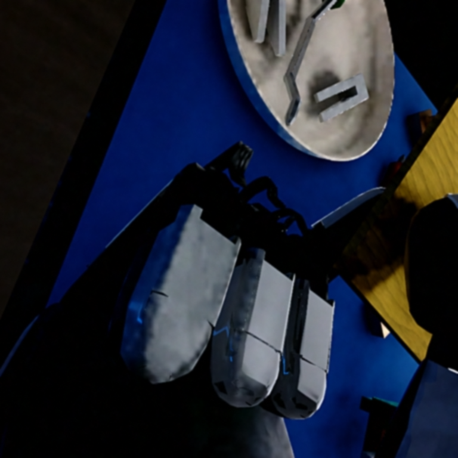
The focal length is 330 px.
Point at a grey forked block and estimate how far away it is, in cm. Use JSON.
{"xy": [351, 93], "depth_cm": 28.2}
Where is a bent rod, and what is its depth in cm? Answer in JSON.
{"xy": [309, 29], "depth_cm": 25.0}
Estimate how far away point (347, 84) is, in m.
0.27
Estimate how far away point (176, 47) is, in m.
0.20
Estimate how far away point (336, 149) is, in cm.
27.8
